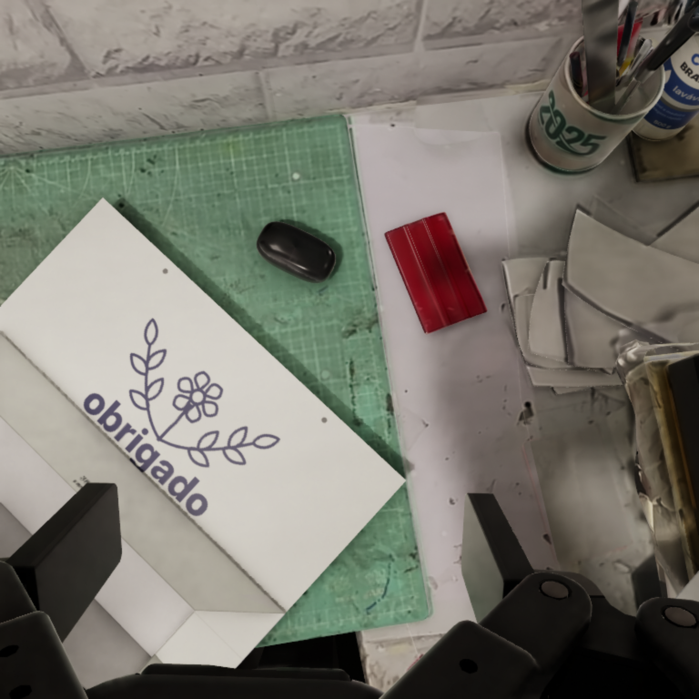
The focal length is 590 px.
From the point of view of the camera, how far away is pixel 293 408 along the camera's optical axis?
1.644 feet

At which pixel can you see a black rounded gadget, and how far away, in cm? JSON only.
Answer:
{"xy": [286, 238], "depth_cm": 51.8}

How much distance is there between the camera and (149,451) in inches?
19.84

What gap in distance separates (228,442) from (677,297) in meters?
0.42

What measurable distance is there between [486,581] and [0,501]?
0.51m

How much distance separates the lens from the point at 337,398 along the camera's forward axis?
1.725 ft

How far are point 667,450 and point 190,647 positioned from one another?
0.40m

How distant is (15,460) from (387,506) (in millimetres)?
323

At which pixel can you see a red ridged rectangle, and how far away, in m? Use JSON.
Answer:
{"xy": [446, 280], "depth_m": 0.545}

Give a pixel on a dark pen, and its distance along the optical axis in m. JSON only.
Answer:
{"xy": [627, 32], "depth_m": 0.467}

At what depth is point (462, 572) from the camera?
0.479 feet

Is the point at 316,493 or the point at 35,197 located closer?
the point at 316,493

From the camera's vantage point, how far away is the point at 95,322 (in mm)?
516

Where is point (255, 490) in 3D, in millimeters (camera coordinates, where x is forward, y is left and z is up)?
(497, 79, -118)

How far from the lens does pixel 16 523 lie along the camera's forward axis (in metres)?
0.50

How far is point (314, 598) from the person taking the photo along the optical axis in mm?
498

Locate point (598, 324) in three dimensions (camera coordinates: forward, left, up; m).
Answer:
(0.534, -0.225, 0.023)

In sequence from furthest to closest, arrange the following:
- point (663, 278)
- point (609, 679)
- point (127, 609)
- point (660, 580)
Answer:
point (663, 278), point (127, 609), point (660, 580), point (609, 679)

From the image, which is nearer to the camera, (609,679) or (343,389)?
(609,679)

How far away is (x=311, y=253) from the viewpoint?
517 millimetres
